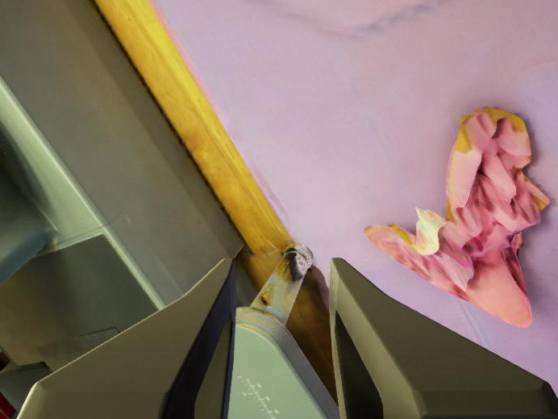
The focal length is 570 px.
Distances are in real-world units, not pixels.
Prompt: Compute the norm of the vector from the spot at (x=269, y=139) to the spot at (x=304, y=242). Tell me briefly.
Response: Approximately 7.3 centimetres.

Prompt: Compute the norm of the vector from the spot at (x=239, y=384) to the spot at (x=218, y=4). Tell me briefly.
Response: Approximately 20.8 centimetres.

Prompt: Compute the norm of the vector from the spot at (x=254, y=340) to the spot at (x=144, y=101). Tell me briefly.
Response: Approximately 15.5 centimetres.

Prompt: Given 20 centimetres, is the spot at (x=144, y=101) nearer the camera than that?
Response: No.

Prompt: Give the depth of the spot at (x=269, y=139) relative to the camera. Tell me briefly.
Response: That's 33.1 centimetres.

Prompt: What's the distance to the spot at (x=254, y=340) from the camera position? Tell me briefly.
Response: Its depth is about 29.7 centimetres.

